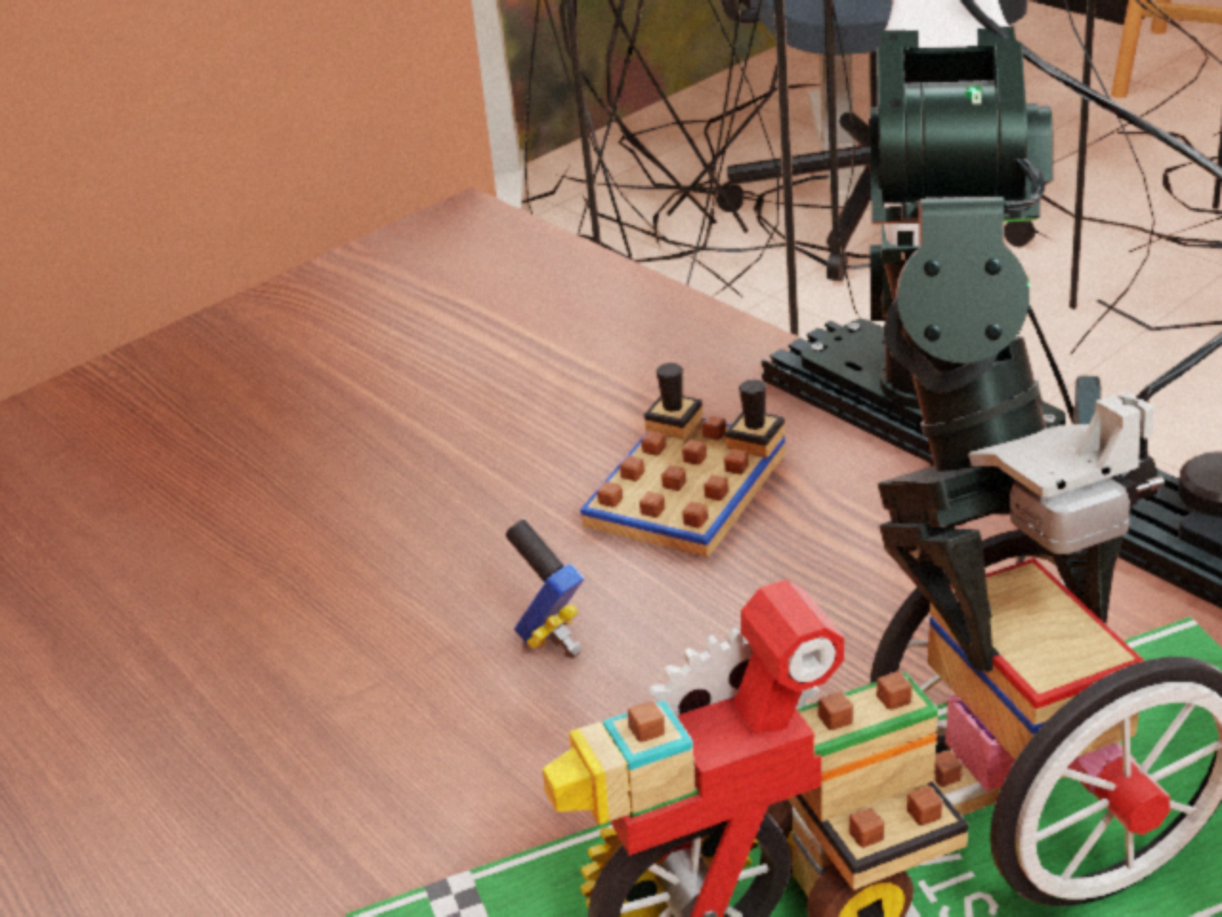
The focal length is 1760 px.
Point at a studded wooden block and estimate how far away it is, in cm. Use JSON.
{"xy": [867, 837], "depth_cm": 83.1}
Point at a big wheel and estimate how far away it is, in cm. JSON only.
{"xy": [1114, 791], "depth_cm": 85.3}
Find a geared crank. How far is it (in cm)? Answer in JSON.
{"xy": [562, 585], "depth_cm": 104.3}
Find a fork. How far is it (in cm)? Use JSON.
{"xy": [757, 726], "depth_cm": 80.0}
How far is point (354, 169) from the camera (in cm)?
153.0
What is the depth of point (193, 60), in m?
1.380
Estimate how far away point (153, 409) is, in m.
1.346
